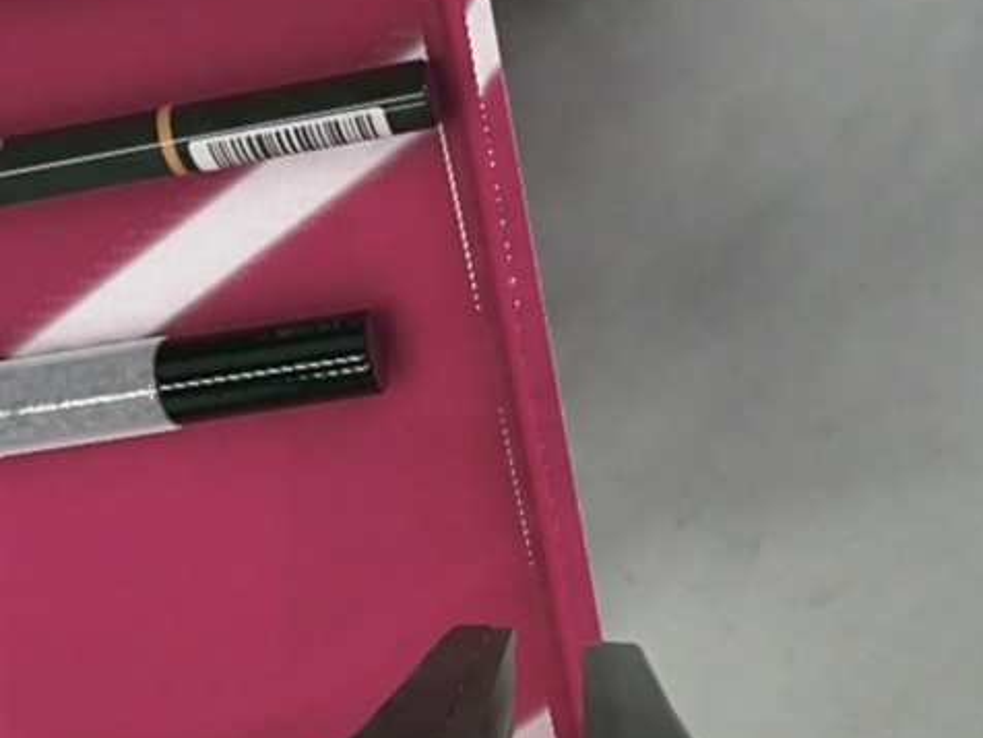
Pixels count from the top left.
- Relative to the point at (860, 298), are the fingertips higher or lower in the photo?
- Lower.
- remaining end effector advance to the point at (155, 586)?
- About 6.9 cm.
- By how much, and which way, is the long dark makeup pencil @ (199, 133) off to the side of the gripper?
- Left by 5.7 cm.
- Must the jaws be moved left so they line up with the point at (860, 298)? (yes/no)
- No.
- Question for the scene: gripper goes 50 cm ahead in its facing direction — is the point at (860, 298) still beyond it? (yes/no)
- No.
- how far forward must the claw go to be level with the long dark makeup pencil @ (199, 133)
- About 10.2 cm.
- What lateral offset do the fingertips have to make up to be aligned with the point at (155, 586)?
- Left by 7.3 cm.
